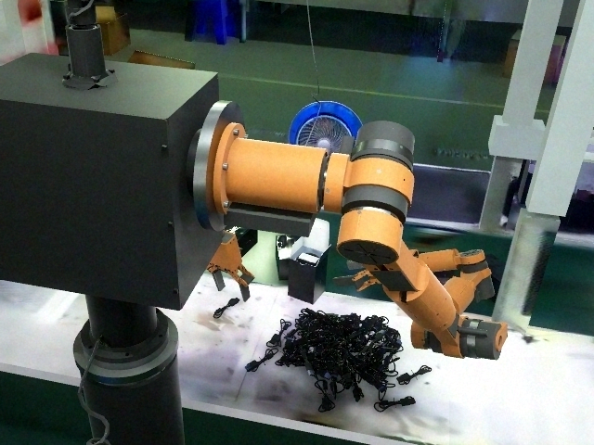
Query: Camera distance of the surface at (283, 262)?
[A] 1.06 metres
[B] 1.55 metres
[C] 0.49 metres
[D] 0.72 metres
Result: [B]
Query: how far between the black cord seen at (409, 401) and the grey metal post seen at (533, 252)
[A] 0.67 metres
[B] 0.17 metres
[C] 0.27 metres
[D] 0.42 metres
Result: [D]
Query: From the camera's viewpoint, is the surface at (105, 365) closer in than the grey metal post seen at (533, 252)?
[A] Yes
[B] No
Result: [A]
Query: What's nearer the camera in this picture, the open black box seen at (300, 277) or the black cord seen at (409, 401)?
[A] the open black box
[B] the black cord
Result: [B]
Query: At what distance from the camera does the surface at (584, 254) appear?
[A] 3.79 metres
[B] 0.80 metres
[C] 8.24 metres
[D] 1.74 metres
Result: [D]
